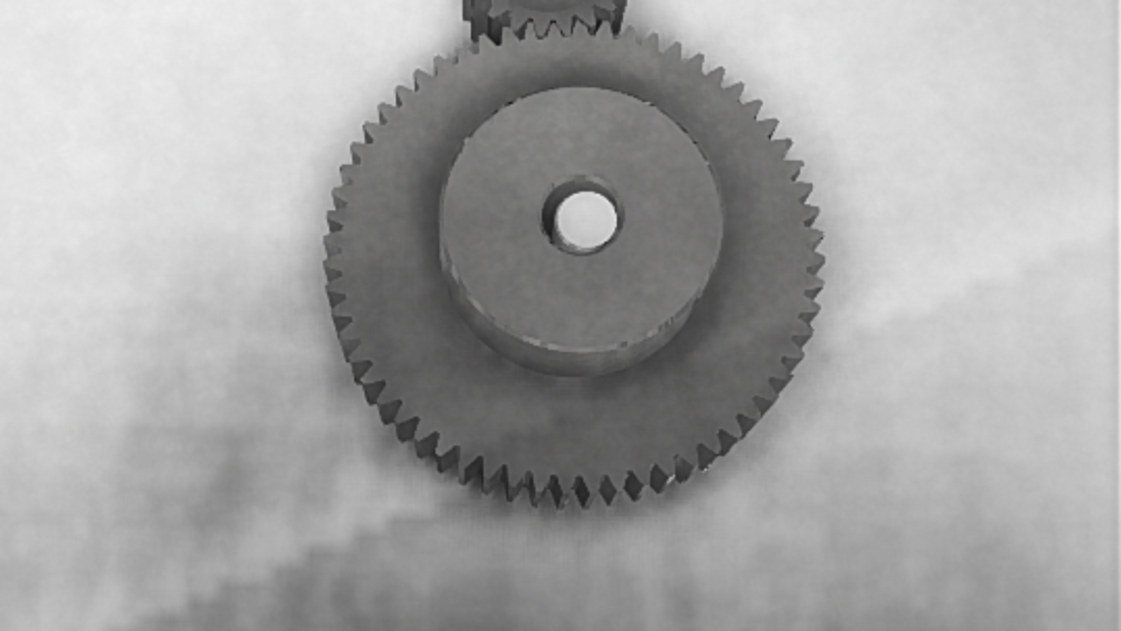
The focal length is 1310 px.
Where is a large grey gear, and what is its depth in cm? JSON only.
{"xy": [728, 315], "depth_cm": 16.3}
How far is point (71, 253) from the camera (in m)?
0.17
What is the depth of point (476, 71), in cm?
16.9
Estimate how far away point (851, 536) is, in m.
0.17
